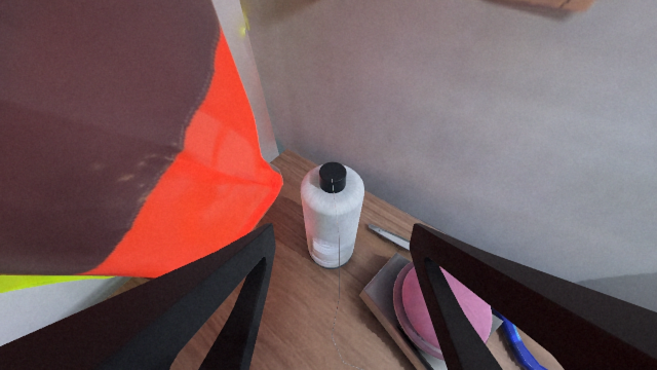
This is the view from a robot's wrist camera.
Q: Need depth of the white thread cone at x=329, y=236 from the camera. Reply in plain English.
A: Depth: 0.159 metres.
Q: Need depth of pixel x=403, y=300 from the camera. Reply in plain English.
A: Depth: 0.154 metres.
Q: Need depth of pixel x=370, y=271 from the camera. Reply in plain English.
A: Depth: 0.218 metres.
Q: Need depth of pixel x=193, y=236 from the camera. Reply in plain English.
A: Depth: 0.151 metres.
